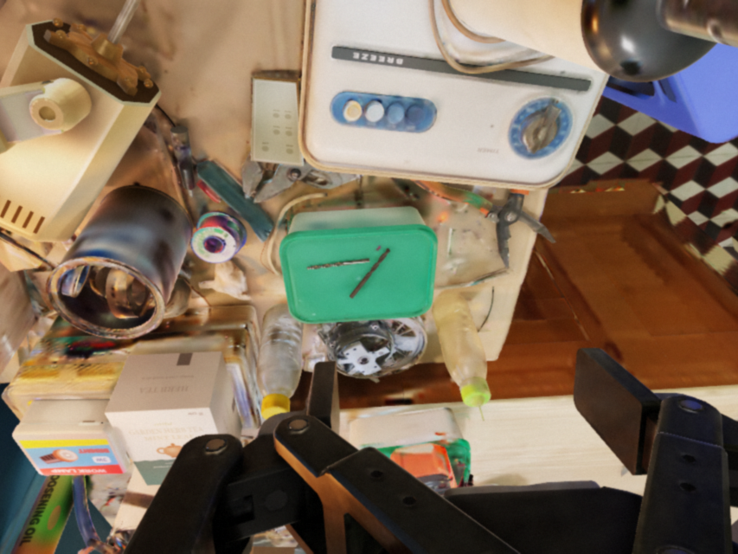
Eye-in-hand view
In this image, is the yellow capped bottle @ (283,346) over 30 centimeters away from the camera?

Yep

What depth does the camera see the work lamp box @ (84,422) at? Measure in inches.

19.0 inches

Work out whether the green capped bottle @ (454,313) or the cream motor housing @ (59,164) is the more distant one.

The green capped bottle

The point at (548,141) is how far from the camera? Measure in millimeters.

442 millimeters

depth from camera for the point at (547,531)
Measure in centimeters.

8.0 centimeters

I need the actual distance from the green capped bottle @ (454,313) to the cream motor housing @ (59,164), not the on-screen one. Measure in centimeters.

44.7 centimeters

